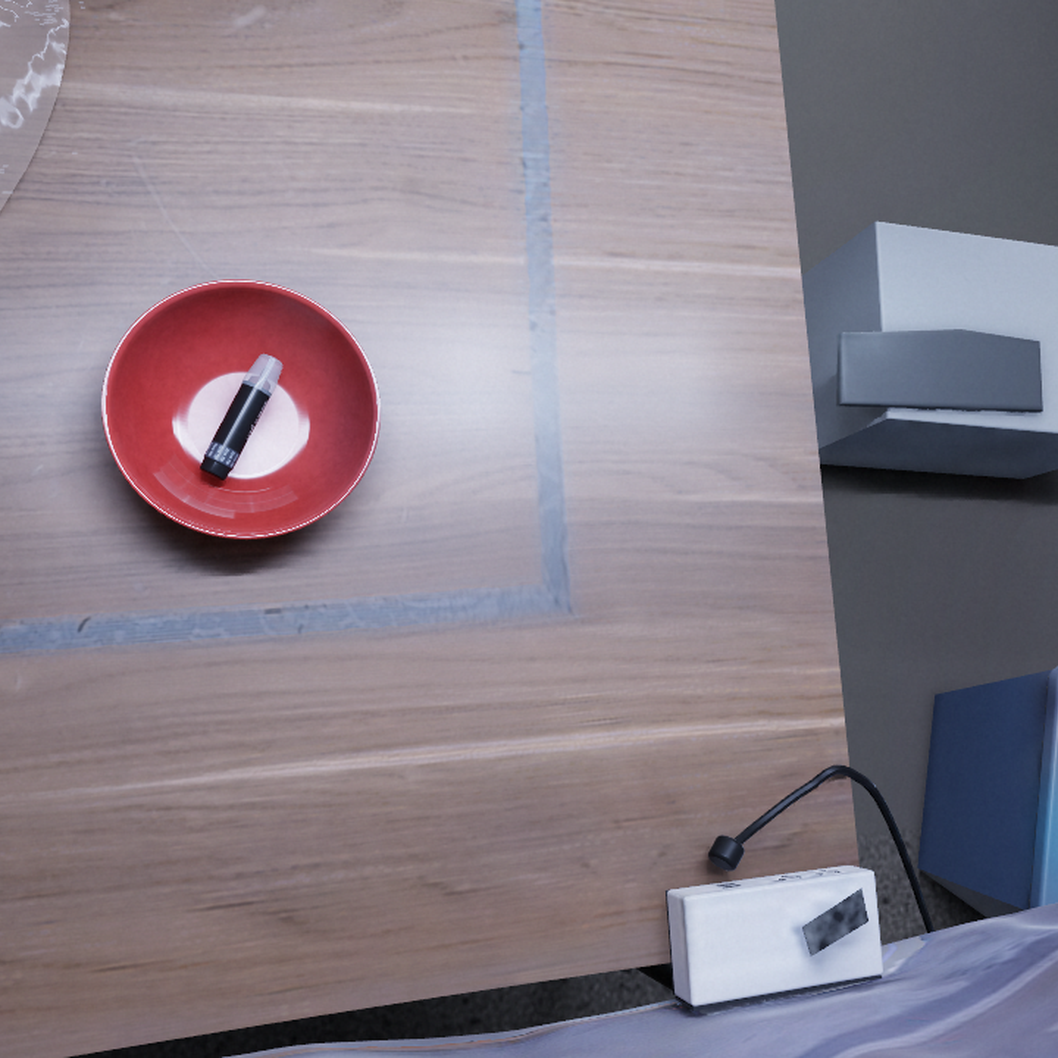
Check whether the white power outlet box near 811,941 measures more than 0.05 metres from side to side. Yep
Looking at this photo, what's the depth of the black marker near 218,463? I'd estimate 0.86 metres.
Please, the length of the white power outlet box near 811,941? My estimate is 0.15 metres.
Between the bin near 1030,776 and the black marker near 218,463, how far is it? Somewhere around 1.14 metres.
